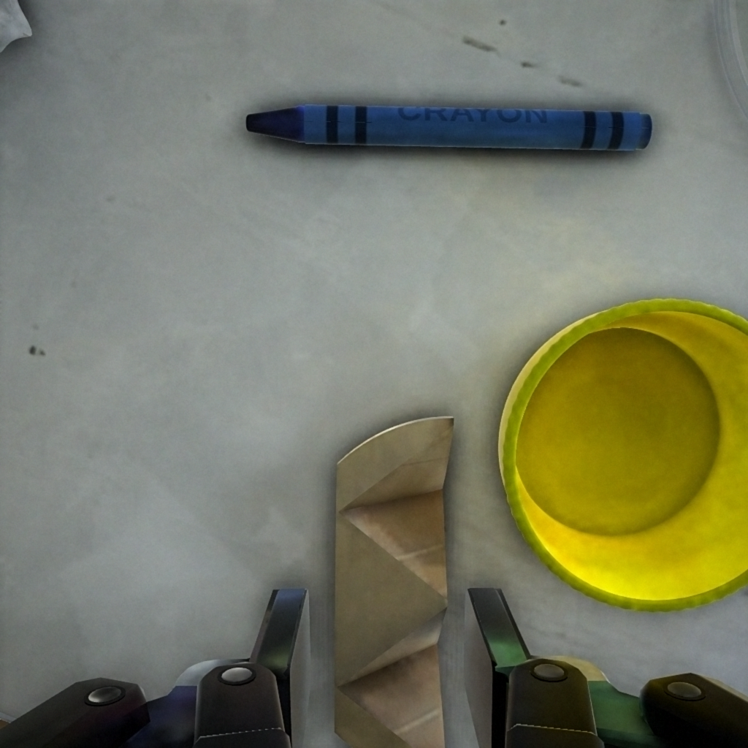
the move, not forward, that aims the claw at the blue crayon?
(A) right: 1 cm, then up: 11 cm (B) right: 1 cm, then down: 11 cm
A

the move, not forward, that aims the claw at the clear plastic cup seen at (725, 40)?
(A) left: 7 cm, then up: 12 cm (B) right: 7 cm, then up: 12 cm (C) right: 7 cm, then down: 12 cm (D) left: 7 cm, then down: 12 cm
B

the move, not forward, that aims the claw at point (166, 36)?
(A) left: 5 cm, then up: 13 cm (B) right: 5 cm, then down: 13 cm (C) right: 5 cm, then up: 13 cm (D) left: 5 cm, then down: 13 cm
A

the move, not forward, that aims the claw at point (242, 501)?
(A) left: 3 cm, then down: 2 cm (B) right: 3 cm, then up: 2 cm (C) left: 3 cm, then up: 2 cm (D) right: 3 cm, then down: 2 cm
C

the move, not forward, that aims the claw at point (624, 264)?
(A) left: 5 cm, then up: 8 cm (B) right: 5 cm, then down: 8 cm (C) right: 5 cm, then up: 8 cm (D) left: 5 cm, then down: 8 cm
C

